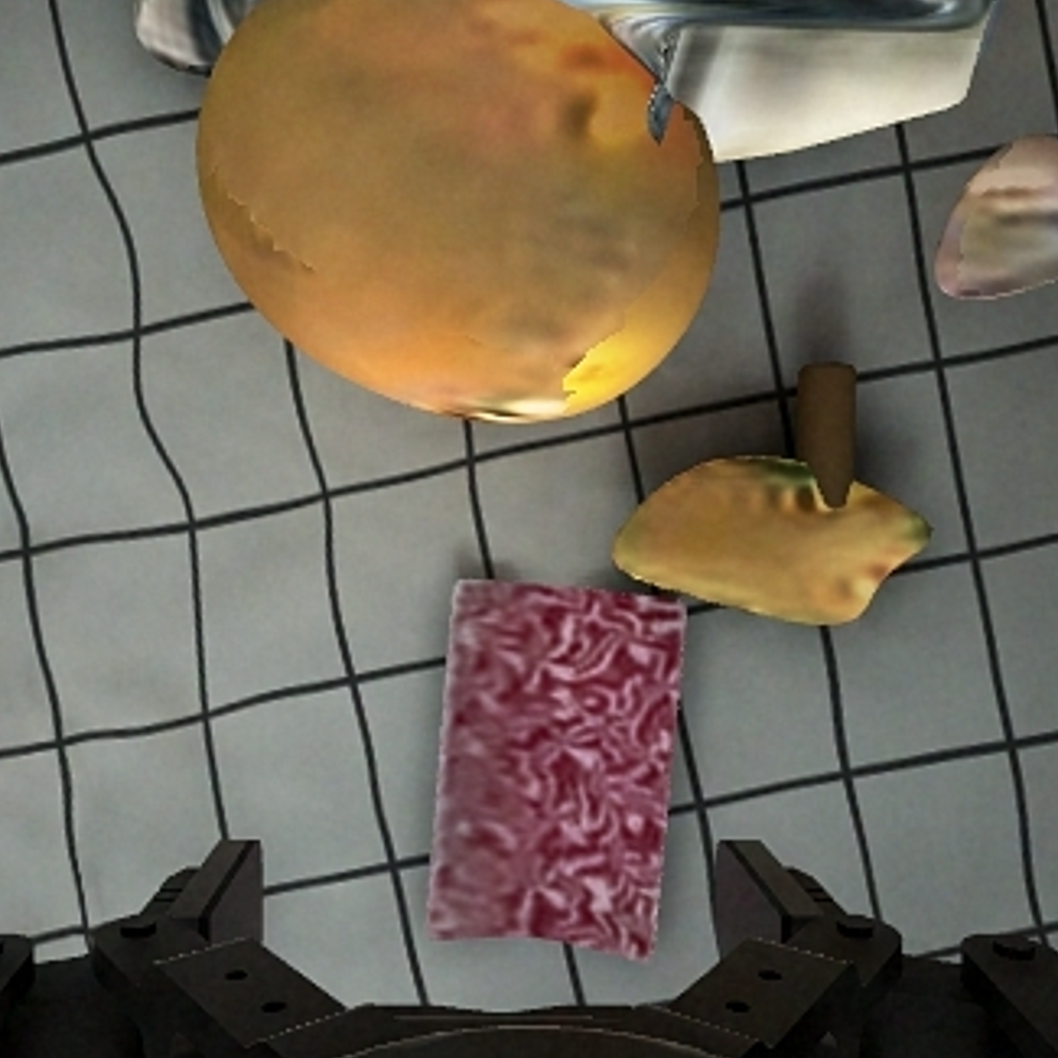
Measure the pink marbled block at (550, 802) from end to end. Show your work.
Actual size ≈ 8.6 cm
Opposite edges: (537, 937), (571, 586)
Apparent size = √((571 − 537)² + (937 − 586)²) = 353 px
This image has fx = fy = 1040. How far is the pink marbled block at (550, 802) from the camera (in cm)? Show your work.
Depth = focal length × actual size / apparent size = 1040 × 8.6 / 353 = 25.3 cm
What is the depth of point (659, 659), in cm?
24.5
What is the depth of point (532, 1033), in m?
0.063
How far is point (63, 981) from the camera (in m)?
0.136
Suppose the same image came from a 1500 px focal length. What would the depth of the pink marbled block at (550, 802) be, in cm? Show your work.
Depth = focal length × actual size / apparent size = 1500 × 8.6 / 353 = 36.5 cm
